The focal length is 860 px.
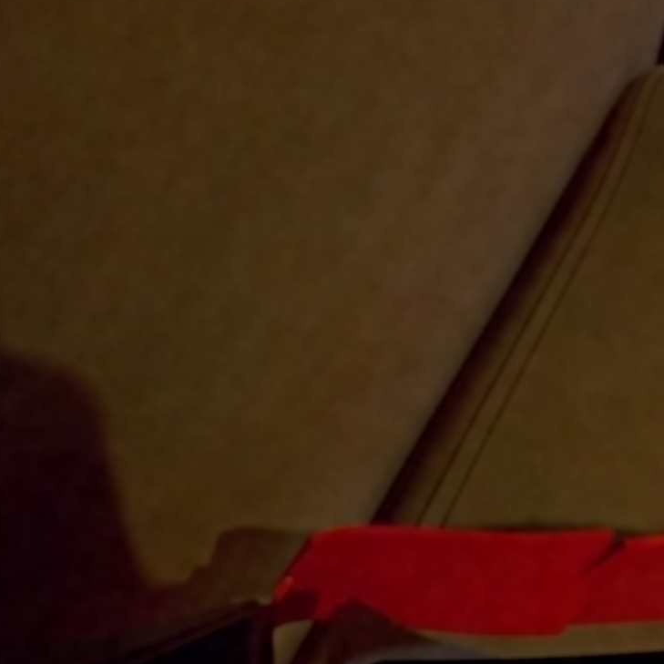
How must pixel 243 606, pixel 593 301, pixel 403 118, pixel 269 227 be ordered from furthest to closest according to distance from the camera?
pixel 593 301 > pixel 403 118 > pixel 269 227 > pixel 243 606

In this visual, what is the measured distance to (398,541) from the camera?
0.320 feet

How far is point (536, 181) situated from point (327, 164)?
16.8 centimetres

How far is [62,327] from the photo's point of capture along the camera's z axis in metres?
0.08

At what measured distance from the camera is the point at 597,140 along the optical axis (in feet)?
1.12

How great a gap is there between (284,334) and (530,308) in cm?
16.0

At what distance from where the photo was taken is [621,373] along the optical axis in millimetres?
241

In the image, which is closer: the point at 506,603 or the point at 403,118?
the point at 506,603

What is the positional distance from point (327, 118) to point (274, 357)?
0.03 m

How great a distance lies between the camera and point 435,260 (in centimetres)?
18.4

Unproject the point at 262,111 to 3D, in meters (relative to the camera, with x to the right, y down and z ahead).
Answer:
(-0.007, -0.024, 0.096)

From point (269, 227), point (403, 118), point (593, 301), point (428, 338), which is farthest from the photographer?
point (593, 301)

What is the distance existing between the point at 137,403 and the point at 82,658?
0.157ft

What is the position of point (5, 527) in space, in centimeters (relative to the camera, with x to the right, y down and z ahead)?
(-3.0, 1.8, 7.9)

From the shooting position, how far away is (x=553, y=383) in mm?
239

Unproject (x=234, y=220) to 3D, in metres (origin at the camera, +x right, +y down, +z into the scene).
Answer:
(-0.011, -0.012, 0.098)

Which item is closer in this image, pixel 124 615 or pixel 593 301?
pixel 124 615

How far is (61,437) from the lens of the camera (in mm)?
82

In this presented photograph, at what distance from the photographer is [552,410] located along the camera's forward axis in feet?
0.76

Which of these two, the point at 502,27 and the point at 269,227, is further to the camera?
the point at 502,27

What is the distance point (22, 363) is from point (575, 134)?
268 mm

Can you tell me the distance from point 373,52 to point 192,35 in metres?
0.04

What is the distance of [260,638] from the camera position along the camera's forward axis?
0.09 m
